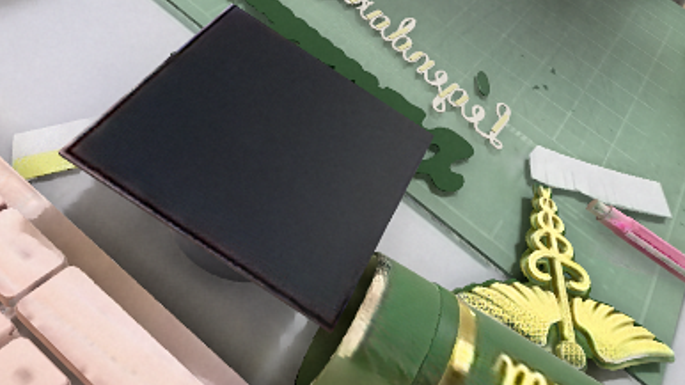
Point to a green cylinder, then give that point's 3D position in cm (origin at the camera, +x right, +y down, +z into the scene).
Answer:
[469, 373], at (2.7, 4.1, 10.0)

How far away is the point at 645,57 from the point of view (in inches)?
12.08

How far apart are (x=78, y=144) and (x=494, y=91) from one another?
196 mm

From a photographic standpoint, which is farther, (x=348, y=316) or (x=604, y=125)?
(x=604, y=125)

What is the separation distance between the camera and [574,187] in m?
0.213

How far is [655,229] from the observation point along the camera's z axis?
0.724 feet

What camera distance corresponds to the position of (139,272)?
0.128 meters

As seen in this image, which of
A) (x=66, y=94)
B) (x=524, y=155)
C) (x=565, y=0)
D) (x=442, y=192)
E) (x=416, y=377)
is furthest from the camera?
(x=565, y=0)

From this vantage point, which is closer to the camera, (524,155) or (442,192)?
(442,192)

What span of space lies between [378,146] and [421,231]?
5.1 cm

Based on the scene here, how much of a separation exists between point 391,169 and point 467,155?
0.077m

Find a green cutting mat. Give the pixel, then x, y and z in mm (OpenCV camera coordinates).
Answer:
(584, 89), at (125, -52, 265)

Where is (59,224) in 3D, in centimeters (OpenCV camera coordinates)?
(-8.1, 0.9, 11.4)

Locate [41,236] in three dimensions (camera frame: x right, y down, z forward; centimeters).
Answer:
(-8.0, 1.2, 10.6)

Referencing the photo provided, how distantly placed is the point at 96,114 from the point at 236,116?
0.066 m

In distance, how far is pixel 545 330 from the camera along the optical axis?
161mm

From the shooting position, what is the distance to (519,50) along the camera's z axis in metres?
0.265

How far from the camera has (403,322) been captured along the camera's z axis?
0.100 m

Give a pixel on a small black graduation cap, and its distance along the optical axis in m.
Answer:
(300,158), 0.125 m

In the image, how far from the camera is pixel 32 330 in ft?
0.309
